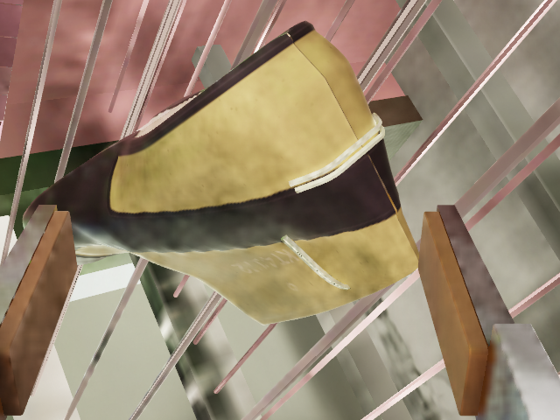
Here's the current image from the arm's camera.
Looking through the camera, the surface at (174, 251) is about 0.319 m away.
Out of the surface at (212, 280) and the surface at (47, 84), the one further from the camera is the surface at (47, 84).
The depth of the surface at (346, 31) minus the depth of the surface at (95, 151) comes out to 0.196 m.
Seen from the camera, the surface at (316, 312) lies at a depth of 0.320 m.
The surface at (346, 31) lies at a distance from the surface at (174, 251) of about 0.934 m.
The camera's distance to the surface at (109, 138) comes out to 1.028 m.
The surface at (95, 151) and the surface at (47, 84) sit about 0.102 m from each other.
